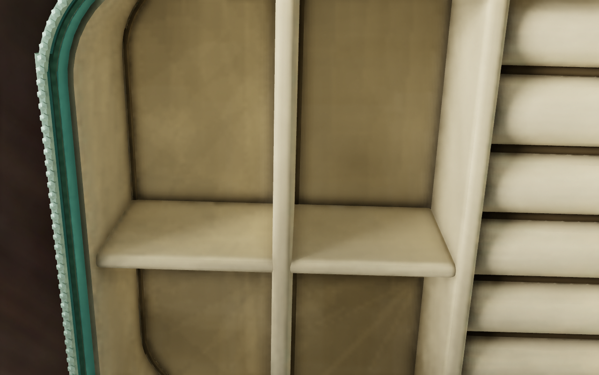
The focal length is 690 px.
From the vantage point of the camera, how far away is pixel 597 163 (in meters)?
0.103

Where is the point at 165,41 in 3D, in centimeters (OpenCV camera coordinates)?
(-2.3, -2.5, 11.6)

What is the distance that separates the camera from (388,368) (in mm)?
139

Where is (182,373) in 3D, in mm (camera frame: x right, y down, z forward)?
(-24, 38, 140)

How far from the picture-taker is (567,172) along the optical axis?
0.102 meters

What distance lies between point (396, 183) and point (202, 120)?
37mm

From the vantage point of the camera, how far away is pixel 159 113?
121 millimetres

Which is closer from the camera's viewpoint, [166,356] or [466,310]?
[466,310]

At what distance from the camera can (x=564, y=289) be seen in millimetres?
111

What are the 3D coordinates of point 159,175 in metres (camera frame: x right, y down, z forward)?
(-0.025, -0.002, 0.125)

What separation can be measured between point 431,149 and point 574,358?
0.042m

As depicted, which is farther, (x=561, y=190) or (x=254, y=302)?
(x=254, y=302)

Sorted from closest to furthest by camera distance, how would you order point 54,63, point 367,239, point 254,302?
point 54,63, point 367,239, point 254,302

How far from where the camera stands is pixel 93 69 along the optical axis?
10.1cm

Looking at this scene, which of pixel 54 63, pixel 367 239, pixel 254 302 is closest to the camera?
pixel 54 63

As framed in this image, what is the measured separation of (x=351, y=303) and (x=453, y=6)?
5.8 centimetres

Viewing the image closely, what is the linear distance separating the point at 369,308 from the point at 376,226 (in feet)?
0.078

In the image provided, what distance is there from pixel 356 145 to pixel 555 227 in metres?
0.036

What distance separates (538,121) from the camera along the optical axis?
9.9cm

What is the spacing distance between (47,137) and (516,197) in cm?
6.8

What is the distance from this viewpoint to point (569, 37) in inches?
3.71

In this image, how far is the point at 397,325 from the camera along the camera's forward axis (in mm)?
135
